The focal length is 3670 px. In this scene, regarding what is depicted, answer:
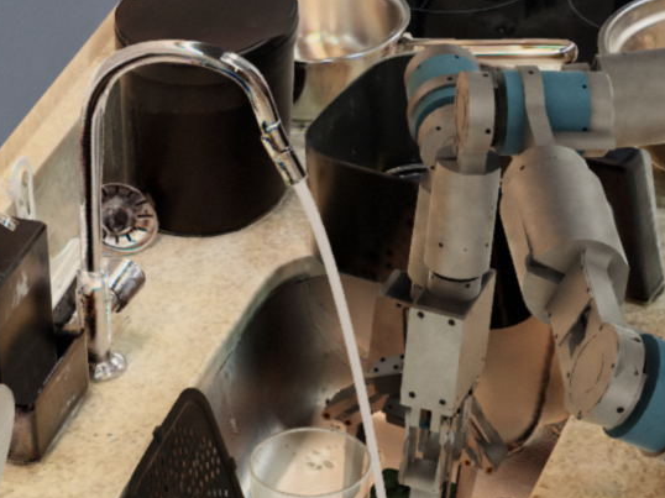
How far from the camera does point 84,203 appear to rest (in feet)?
9.103

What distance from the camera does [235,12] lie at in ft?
9.795

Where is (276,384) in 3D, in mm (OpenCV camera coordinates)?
(-46, 112, 3031)

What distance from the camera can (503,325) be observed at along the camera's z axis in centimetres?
289.1

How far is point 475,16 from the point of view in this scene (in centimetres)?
331.3

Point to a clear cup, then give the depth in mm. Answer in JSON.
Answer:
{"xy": [331, 465], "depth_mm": 2556}

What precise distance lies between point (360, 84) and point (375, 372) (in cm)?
43.0

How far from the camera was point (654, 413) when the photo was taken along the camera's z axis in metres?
2.280

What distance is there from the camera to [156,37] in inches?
116.04

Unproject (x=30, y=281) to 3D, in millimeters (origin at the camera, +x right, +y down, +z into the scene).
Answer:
(-225, 24, 2747)

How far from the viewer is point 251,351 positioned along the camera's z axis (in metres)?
2.967

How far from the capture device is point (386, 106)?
306.7cm
